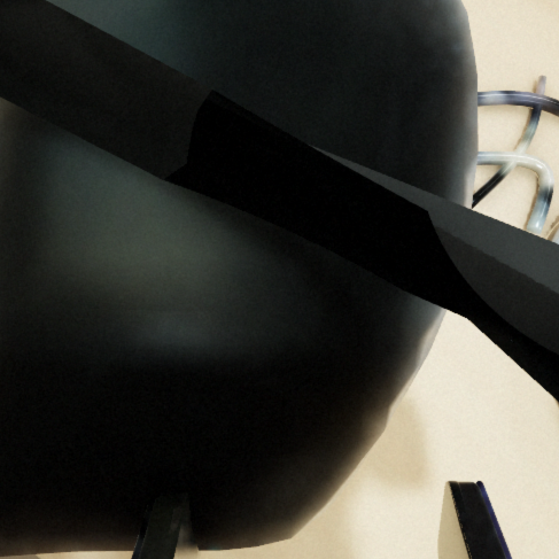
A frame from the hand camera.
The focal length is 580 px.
**Question:** So is the point at column 37, row 279 further from the camera than 20 centimetres, would you say?
A: No
B: Yes
**Answer:** A

**Question:** Work out how far the point at column 32, row 207 is from the camera's viewpoint.
A: 24 centimetres
B: 11 centimetres
**Answer:** B

**Question:** For this image, determine the depth of the point at column 510, row 456.
A: 15 centimetres
B: 27 centimetres
C: 8 centimetres
D: 50 centimetres
**Answer:** B

